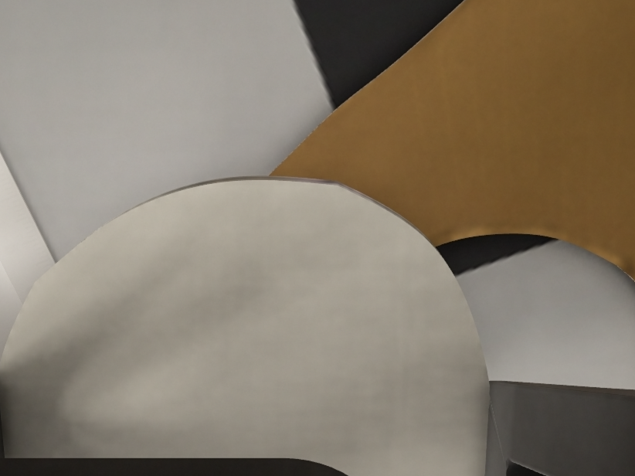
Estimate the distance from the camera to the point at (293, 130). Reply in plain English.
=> The depth of the point at (293, 130) is 17.0 centimetres.
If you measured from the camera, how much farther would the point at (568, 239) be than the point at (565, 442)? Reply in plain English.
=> The point at (568, 239) is farther from the camera than the point at (565, 442) by 8.5 centimetres.
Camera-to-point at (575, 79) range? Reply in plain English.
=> The point at (575, 79) lies at roughly 16.3 centimetres from the camera.
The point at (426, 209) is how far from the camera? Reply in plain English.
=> Measured from the camera, the point at (426, 209) is 16.9 centimetres away.
